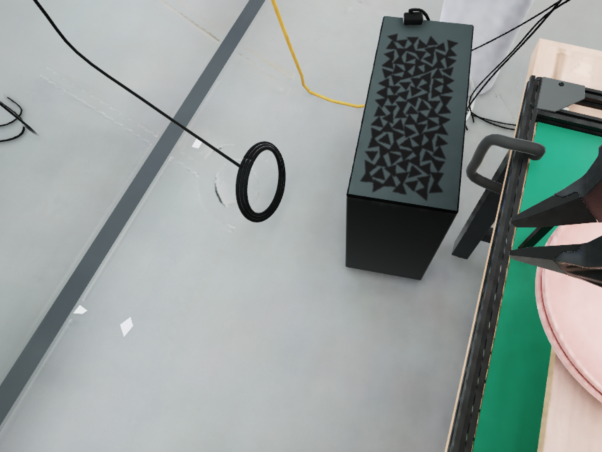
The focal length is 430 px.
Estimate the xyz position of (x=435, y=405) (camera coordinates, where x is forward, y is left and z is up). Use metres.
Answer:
(1.161, -0.369, -0.492)

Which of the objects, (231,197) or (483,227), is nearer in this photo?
(483,227)

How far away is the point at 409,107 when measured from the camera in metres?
1.00

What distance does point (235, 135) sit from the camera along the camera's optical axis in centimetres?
162.6

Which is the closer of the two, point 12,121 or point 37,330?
point 37,330

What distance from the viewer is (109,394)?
125.3 cm

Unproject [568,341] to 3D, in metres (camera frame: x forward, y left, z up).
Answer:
(0.338, -0.217, -0.094)

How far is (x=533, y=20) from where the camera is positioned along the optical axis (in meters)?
1.77

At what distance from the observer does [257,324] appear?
4.275ft

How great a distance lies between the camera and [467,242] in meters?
1.23

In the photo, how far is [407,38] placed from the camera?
1.09 m

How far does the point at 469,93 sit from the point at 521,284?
1.27m

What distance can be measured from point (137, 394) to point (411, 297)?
850 millimetres

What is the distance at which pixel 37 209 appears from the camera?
5.095 feet

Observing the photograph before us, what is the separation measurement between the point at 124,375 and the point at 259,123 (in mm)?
972

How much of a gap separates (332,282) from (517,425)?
2.919 feet

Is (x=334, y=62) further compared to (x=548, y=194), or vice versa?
(x=334, y=62)
